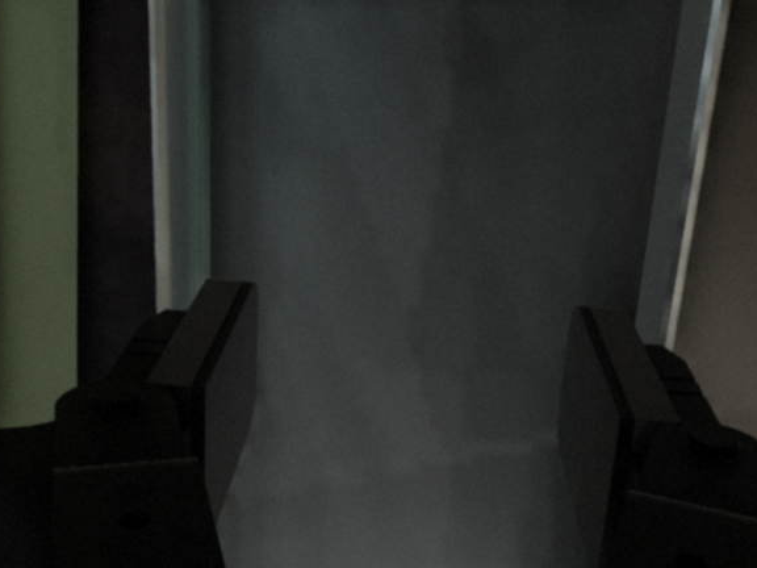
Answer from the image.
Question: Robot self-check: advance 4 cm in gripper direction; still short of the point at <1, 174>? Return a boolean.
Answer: True

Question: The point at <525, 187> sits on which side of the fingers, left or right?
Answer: Right

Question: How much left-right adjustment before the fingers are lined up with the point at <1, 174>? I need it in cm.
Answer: Left: 9.6 cm

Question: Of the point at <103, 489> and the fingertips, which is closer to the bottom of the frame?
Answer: The point at <103, 489>

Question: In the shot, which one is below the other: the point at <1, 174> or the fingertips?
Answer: The fingertips

